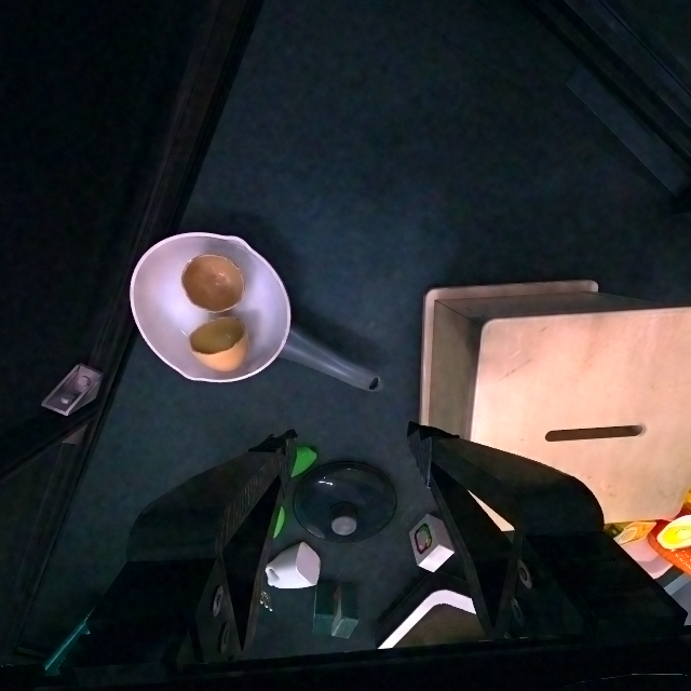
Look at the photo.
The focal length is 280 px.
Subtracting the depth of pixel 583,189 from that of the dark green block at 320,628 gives 107 mm.
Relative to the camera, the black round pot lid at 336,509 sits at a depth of 301 mm.
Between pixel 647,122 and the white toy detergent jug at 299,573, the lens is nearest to pixel 647,122.
